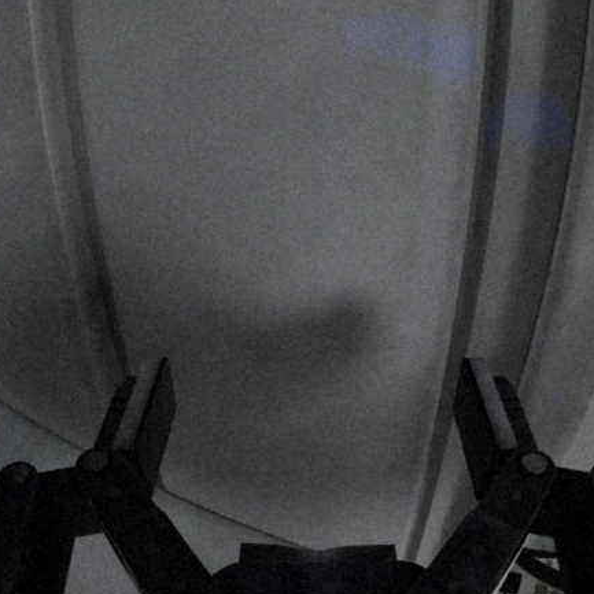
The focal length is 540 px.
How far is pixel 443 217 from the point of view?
0.600 ft

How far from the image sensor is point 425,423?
236 millimetres

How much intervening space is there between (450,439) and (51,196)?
0.24m

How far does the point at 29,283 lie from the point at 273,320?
17.9 cm

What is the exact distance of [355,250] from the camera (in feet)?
0.67

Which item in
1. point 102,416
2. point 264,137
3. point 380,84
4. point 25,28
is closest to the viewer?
point 380,84

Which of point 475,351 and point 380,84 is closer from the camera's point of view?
point 380,84

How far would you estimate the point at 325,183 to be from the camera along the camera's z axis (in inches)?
7.70

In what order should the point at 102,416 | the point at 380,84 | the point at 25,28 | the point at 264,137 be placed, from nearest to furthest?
1. the point at 380,84
2. the point at 264,137
3. the point at 25,28
4. the point at 102,416

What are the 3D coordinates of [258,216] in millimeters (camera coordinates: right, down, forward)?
(-16, -33, 216)

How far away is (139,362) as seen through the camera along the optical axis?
30.6 centimetres

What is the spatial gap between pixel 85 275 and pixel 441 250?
8.14 inches

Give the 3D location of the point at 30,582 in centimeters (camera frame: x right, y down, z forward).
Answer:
(-6.3, 7.0, 10.7)

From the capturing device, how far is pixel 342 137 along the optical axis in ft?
0.60

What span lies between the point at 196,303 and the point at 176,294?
12 millimetres

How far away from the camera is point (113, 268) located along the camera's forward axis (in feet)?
0.90

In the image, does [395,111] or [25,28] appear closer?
[395,111]

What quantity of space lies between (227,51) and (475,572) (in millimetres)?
181

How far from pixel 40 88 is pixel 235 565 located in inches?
9.28

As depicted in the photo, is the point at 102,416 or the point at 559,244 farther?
the point at 102,416

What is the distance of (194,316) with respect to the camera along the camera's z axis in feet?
0.86

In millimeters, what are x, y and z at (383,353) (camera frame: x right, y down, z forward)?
(36, 24, 225)

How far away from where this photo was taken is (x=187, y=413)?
1.020 ft
